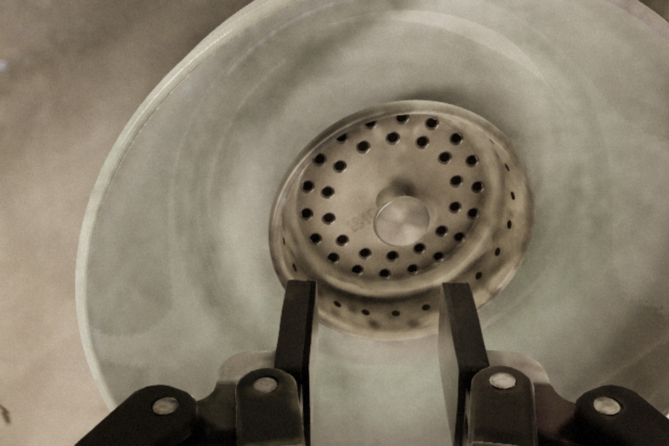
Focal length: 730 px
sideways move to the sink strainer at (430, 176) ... 2cm to the right.
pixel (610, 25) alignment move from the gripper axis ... 6cm to the right / 7cm up.
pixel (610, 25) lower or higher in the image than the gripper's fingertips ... Higher.
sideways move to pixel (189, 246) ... 6cm to the left.
